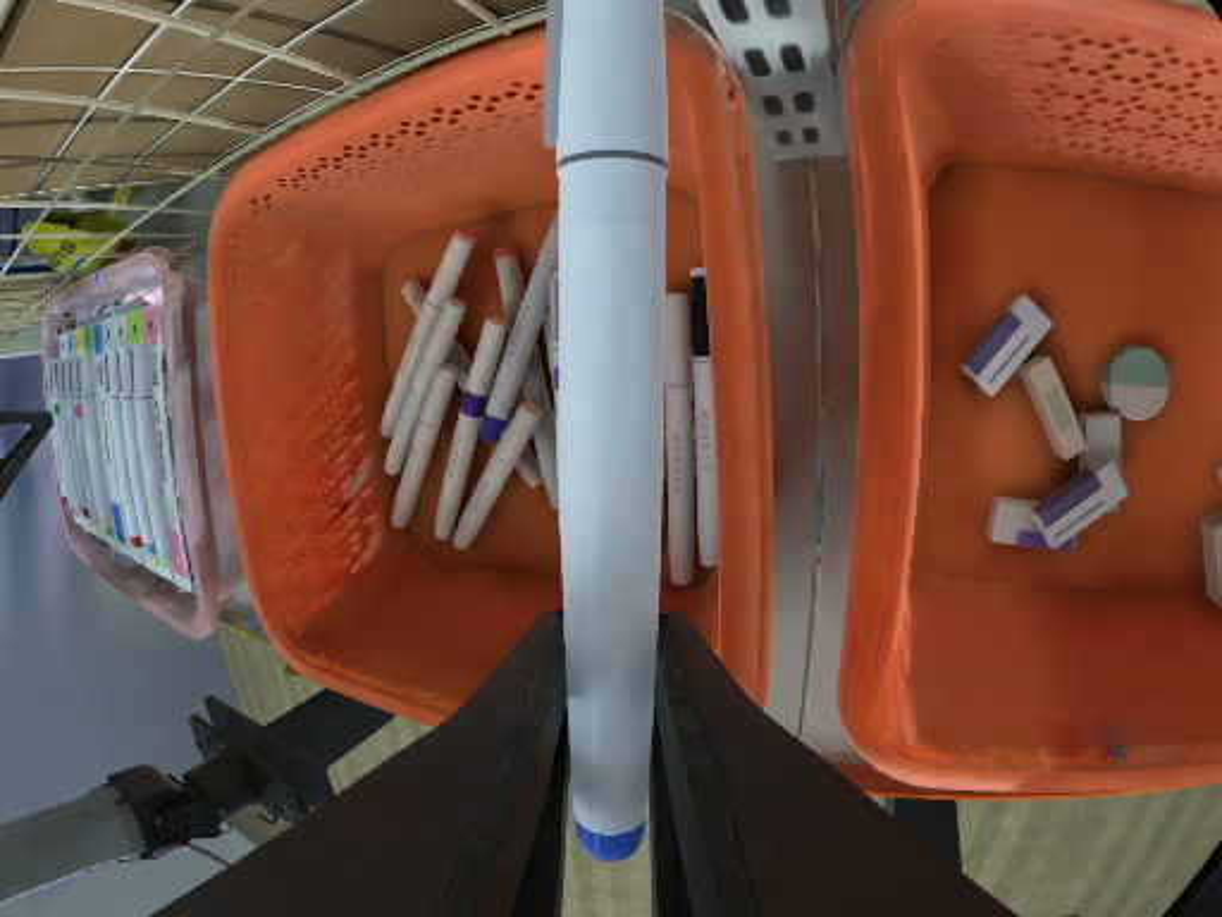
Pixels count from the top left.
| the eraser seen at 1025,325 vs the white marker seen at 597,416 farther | eraser |
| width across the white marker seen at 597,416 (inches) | 0.5 |
